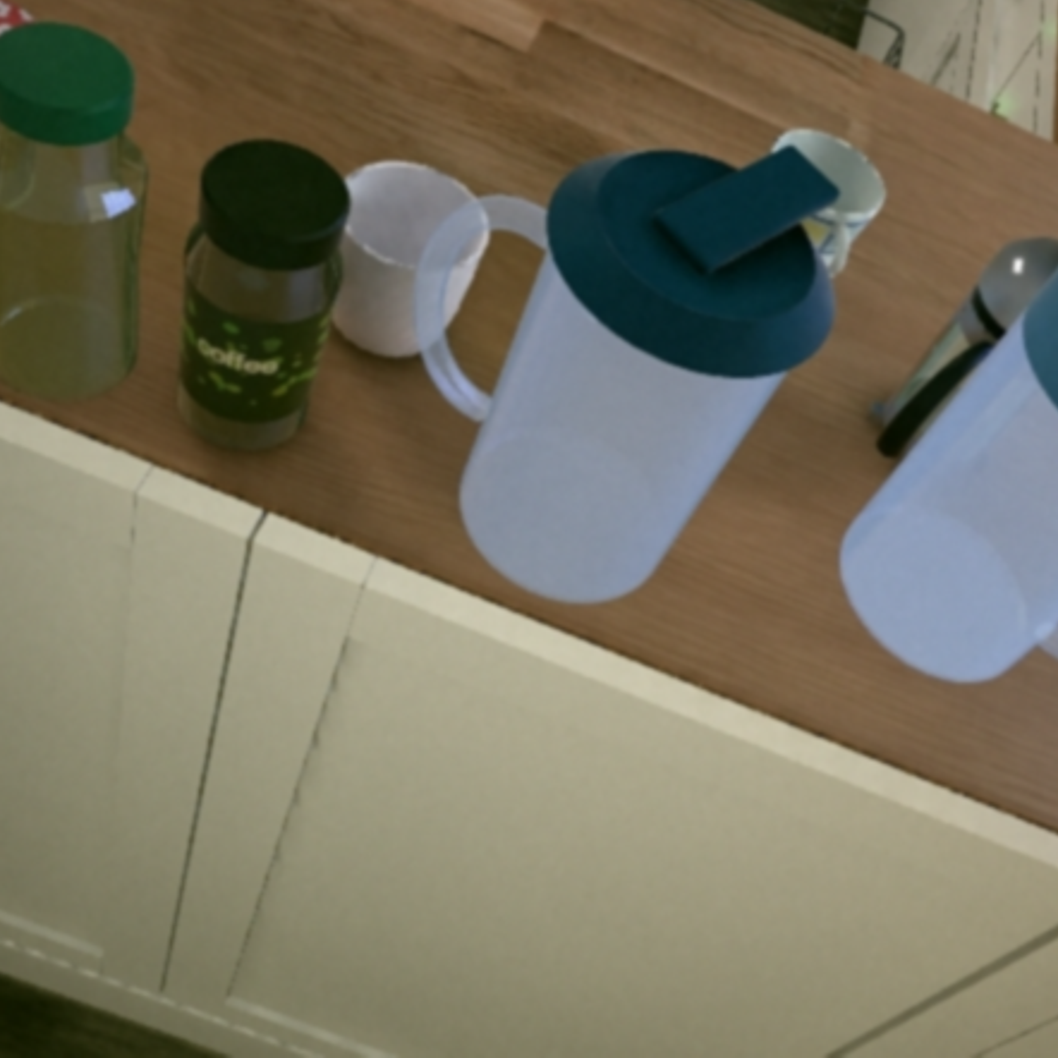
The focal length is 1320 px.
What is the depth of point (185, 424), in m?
0.668
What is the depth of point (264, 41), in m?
0.859
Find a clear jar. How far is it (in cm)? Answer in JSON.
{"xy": [20, 63], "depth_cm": 52.7}
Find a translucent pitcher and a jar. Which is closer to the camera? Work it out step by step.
Translucent pitcher: pixel (721, 245), depth: about 54.1 cm
Jar: pixel (250, 360), depth: about 60.8 cm
Depths: 54.1 < 60.8
Closer: translucent pitcher
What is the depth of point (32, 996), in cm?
130.4
